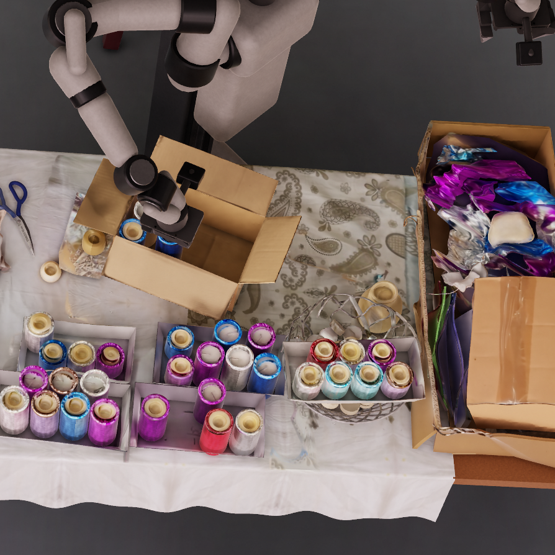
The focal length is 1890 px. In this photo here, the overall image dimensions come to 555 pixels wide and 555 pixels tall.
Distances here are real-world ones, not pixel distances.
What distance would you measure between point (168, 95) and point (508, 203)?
729mm

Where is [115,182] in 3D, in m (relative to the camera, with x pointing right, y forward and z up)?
(-0.281, 3.280, 0.166)

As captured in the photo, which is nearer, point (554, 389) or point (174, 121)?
point (554, 389)

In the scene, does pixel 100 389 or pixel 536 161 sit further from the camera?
pixel 536 161

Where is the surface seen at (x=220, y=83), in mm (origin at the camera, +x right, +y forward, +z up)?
(-108, 3575, 368)

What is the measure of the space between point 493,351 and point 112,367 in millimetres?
699

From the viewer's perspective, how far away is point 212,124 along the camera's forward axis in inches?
145.99

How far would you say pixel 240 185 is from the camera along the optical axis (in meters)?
3.589

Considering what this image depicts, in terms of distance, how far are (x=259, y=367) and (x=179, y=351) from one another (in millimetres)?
158

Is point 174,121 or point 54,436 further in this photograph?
point 174,121

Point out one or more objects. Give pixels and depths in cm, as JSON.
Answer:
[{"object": "closed cardboard box", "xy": [500, 380], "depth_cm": 339.7}, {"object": "blue cylinder", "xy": [266, 374], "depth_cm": 345.2}, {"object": "crumpled white scrap", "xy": [462, 284], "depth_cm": 354.6}, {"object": "crumpled purple foil", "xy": [451, 188], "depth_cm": 365.8}]

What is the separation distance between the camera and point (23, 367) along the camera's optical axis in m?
3.495

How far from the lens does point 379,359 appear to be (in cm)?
343.4

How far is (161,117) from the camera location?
3950 millimetres

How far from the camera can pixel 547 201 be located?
3.670 m

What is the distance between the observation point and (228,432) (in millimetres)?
3384

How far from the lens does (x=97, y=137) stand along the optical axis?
10.663ft

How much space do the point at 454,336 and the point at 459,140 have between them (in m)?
0.427
